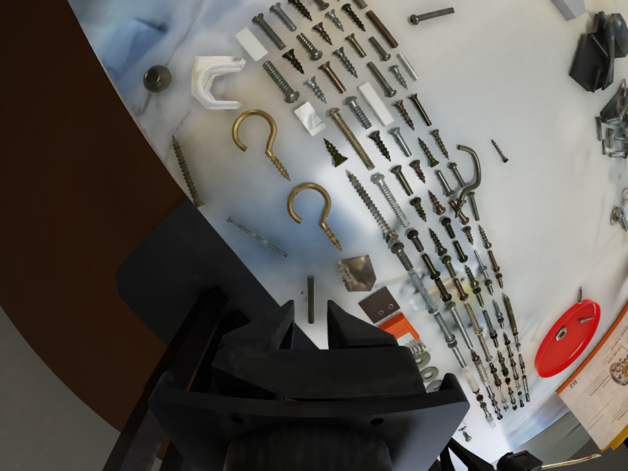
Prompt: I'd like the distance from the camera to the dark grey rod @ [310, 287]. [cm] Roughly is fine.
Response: 17

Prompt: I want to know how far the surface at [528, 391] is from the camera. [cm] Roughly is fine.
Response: 23

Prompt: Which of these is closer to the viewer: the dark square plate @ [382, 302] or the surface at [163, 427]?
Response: surface at [163, 427]

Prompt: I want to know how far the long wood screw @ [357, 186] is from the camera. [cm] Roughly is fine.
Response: 15

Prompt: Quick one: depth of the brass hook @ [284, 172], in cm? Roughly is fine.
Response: 15

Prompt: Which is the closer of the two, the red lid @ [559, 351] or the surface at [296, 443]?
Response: surface at [296, 443]

